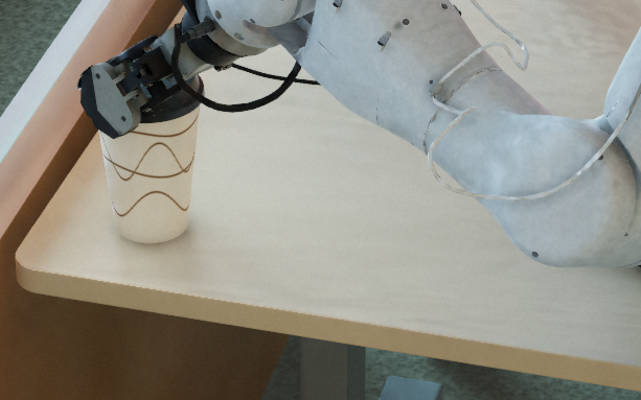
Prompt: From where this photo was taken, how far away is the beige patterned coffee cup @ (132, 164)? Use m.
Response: around 2.20 m

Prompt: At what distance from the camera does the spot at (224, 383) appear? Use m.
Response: around 3.10 m

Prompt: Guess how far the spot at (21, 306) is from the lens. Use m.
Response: around 2.34 m

